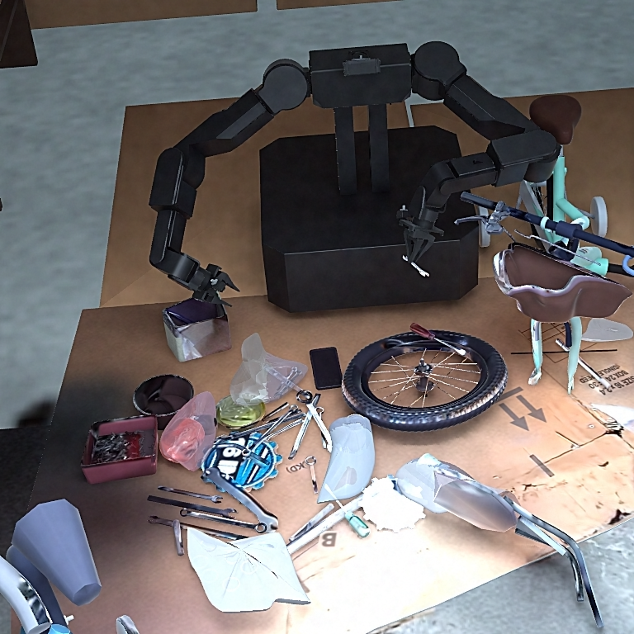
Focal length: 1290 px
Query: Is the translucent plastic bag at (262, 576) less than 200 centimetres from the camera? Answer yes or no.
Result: No
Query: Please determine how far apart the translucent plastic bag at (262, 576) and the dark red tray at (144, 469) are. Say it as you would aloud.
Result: Fifty-one centimetres
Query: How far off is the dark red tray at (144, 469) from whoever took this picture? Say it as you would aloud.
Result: Three hundred twenty-six centimetres
